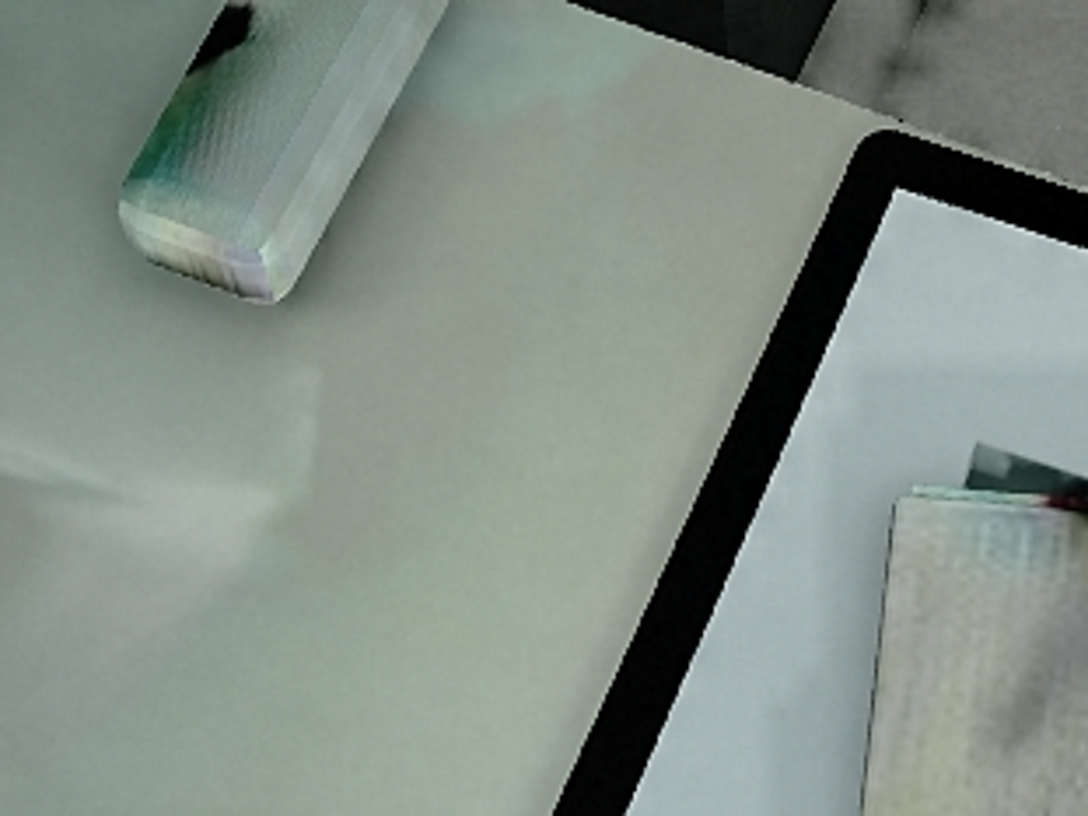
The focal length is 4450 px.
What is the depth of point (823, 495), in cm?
104.4
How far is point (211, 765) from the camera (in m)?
1.02
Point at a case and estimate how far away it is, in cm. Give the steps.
Pixel: (190, 194)
Endpoints: (185, 70), (360, 165)
Span in pixels = sqrt((360 - 185)**2 + (165 - 70)**2) = 199 px
True span ~ 4.6 cm
Depth = focal length * true span / span in pixels = 4450 * 4.6 / 199 = 102.9 cm
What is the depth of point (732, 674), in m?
1.02
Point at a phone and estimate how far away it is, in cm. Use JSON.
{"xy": [1030, 614], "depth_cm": 102.1}
